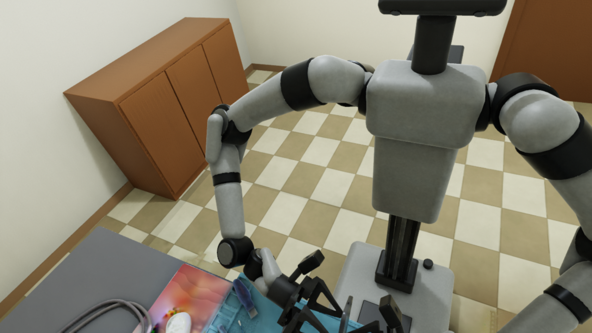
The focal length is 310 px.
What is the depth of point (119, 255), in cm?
99.2
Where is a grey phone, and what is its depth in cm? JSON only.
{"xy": [343, 319], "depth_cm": 54.9}
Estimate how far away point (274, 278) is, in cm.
61.7
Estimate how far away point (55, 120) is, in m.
1.771
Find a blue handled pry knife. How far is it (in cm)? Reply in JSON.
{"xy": [247, 302], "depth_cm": 80.0}
